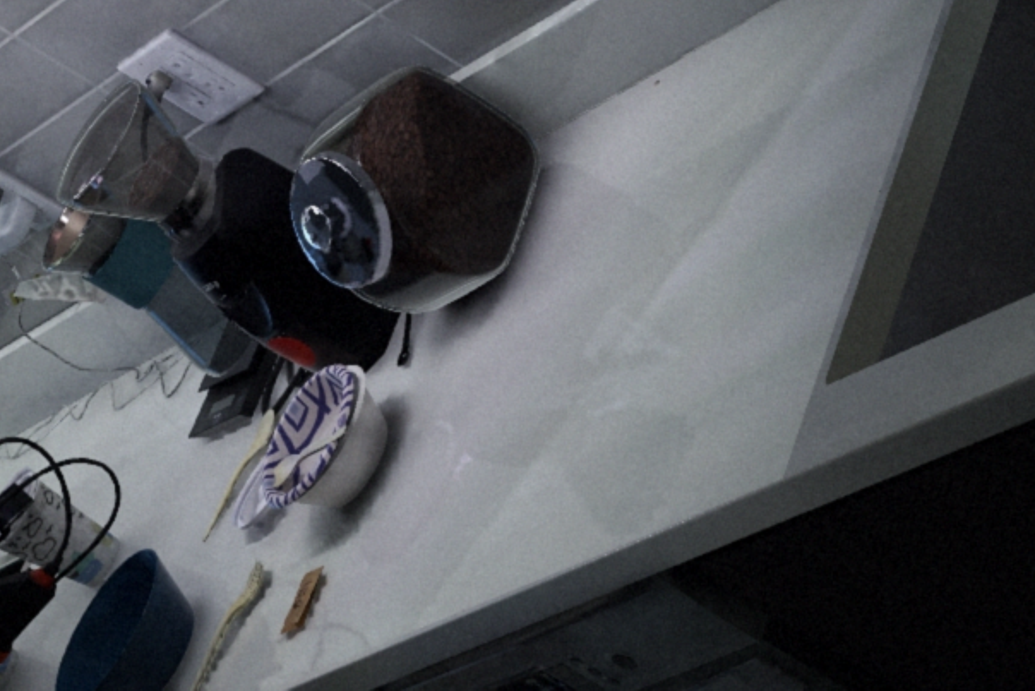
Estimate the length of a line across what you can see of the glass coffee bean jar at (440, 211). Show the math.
True span ≈ 21.2 cm
Edges: (370, 85), (481, 285)
Span in pixels = √((481 - 370)² + (285 - 85)²) = 229 px
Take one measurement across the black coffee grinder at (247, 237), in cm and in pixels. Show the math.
True span ≈ 33.2 cm
Edges: (118, 144), (390, 340)
Span in pixels = √((390 - 118)² + (340 - 144)²) = 335 px
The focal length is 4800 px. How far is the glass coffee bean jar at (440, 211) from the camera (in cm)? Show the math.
Depth = focal length × true span / span in pixels = 4800 × 21.2 / 229 = 444.4 cm
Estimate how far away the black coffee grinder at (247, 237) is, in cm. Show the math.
Depth = focal length × true span / span in pixels = 4800 × 33.2 / 335 = 475.7 cm
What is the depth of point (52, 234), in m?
4.93
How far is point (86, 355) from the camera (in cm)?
531.2
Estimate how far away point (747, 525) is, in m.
3.81
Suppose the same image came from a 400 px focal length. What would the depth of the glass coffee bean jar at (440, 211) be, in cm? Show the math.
Depth = focal length × true span / span in pixels = 400 × 21.2 / 229 = 37.0 cm
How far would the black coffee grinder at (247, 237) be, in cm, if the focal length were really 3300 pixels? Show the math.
Depth = focal length × true span / span in pixels = 3300 × 33.2 / 335 = 327.0 cm
